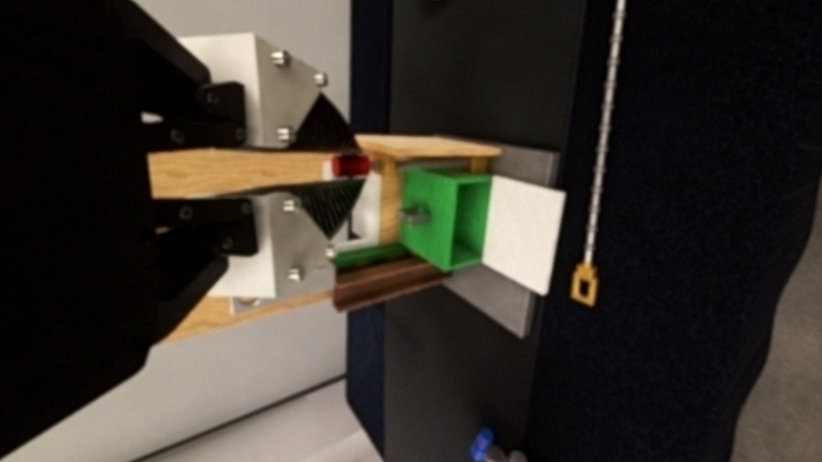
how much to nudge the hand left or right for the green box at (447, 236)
7.1 cm right
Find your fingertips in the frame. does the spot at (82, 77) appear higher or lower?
higher
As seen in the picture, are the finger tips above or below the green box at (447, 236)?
above
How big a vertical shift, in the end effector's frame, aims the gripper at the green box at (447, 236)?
6.6 cm down
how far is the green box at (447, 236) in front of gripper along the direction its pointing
5.6 cm
